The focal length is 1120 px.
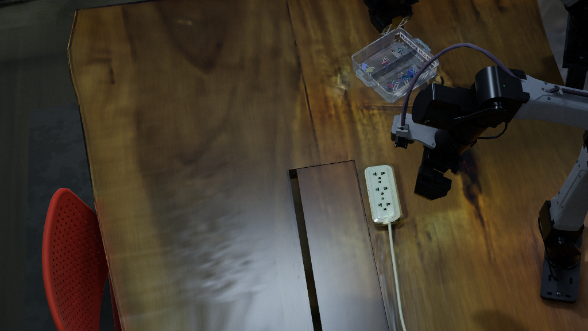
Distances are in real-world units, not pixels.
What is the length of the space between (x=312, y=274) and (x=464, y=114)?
23.25 inches

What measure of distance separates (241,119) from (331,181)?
271 millimetres

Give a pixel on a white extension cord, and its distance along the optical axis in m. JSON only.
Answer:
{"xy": [389, 227], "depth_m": 2.292}

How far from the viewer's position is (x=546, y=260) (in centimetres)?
220.3

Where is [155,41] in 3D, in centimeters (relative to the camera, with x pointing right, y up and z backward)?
(-33.2, 29.7, -268.4)

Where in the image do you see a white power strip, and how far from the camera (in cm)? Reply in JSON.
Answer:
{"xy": [381, 209], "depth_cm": 231.2}

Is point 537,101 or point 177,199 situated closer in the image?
point 537,101

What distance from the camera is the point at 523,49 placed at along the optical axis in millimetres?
2573

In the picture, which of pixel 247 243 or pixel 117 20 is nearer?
pixel 247 243

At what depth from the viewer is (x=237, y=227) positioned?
2338mm

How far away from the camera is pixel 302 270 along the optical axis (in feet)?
7.419

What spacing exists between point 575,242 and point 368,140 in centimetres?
53.6

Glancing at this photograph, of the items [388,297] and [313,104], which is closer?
[388,297]

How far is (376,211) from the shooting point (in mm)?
2310

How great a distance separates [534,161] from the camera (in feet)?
7.805

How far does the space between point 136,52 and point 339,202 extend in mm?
663

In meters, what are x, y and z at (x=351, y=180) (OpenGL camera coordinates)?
(0.123, -0.031, -2.388)

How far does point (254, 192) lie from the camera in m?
2.389

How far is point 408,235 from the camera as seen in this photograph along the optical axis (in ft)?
7.519
